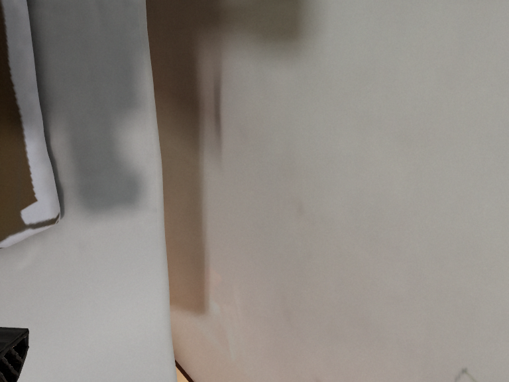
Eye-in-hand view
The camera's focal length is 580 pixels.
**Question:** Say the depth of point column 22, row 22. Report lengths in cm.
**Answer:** 28 centimetres

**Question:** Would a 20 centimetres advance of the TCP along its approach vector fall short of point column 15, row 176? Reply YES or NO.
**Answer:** NO

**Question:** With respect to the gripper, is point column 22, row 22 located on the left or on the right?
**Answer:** Left

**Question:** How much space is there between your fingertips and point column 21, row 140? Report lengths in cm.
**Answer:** 12 centimetres

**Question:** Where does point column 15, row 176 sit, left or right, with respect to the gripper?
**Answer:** Left

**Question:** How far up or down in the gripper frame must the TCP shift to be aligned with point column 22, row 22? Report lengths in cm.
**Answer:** 6 centimetres up

